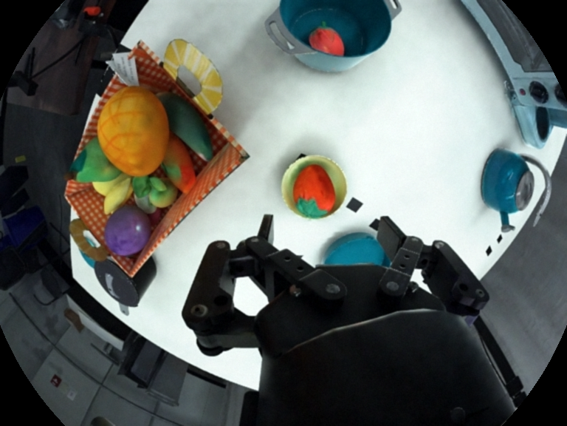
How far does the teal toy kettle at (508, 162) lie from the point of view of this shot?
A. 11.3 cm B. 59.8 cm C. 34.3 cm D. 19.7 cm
D. 19.7 cm
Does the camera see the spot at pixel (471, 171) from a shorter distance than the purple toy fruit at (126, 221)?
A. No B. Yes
A. No
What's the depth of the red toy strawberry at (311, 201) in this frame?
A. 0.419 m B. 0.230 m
B. 0.230 m
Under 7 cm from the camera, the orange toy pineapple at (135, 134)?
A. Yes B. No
B. No
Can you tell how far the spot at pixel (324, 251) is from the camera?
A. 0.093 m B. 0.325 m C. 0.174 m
B. 0.325 m
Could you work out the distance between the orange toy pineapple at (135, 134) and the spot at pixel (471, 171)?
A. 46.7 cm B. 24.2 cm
A. 46.7 cm
